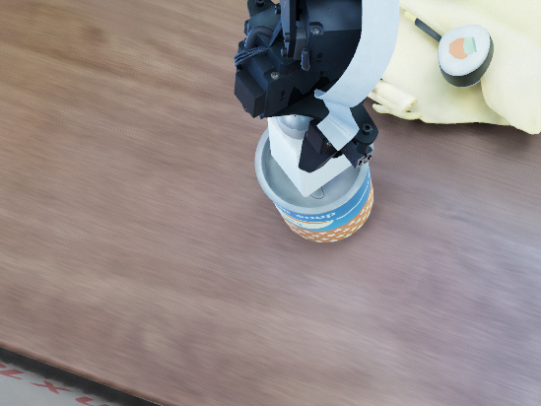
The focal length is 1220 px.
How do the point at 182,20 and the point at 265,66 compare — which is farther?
the point at 182,20

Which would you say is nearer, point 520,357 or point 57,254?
point 520,357

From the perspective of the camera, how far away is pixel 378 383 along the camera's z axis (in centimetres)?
74.2

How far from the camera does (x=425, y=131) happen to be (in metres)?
0.786

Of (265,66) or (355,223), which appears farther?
(355,223)

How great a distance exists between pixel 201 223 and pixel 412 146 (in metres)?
0.145

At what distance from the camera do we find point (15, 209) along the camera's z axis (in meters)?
0.810

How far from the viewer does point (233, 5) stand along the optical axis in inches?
32.74

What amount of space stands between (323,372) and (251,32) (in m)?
0.267

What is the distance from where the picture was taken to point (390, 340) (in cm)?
74.9

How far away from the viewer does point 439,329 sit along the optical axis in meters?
0.747

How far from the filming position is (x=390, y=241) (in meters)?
0.767

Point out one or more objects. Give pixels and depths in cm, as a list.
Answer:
- sushi roll (470,60): 74.5 cm

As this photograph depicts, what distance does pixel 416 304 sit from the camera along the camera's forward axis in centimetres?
75.3

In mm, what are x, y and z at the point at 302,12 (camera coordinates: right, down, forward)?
(14, -84, 539)

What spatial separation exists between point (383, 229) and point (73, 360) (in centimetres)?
21.3

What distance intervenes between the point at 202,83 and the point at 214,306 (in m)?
0.154

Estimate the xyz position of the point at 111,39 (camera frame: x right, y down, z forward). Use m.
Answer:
(-0.109, -0.112, 0.837)
